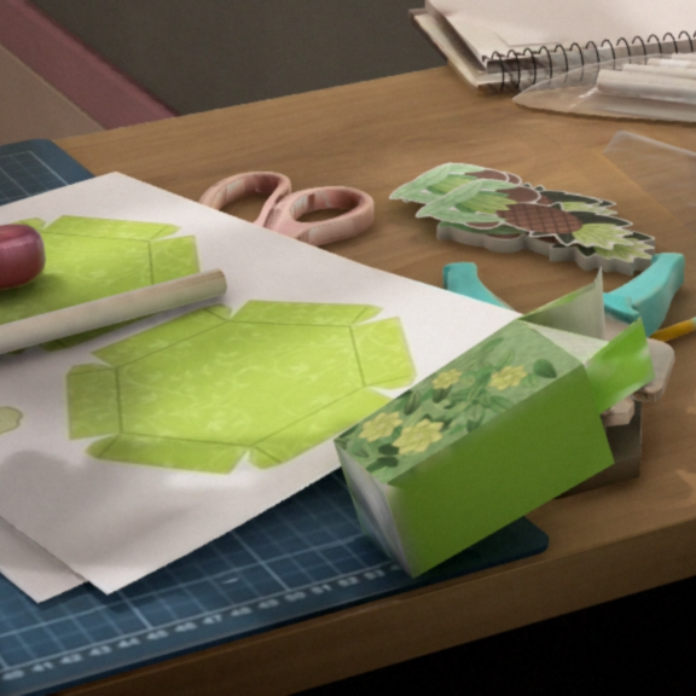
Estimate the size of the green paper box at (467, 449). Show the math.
True size ~ 11.5 cm
Opposite edges: (357, 517), (647, 340)
Size in pixels = sqrt((647 - 357)**2 + (517 - 340)**2) = 340 px
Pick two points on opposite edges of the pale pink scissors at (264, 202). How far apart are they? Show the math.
True size ~ 7.9 cm
Opposite edges: (205, 191), (371, 224)
Size in pixels = sqrt((371 - 205)**2 + (224 - 191)**2) = 169 px
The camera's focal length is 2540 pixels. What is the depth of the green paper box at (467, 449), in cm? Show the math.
Distance = focal length * true size / size in pixels = 2540 * 11.5 / 340 = 85.9 cm
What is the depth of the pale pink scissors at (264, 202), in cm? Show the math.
Distance = focal length * true size / size in pixels = 2540 * 7.9 / 169 = 118.7 cm
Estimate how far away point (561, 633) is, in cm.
95.6
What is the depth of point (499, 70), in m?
1.296
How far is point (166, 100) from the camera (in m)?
2.634
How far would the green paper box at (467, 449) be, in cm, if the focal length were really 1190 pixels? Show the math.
Distance = focal length * true size / size in pixels = 1190 * 11.5 / 340 = 40.2 cm
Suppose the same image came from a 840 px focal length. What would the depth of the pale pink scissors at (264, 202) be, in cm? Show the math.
Distance = focal length * true size / size in pixels = 840 * 7.9 / 169 = 39.3 cm
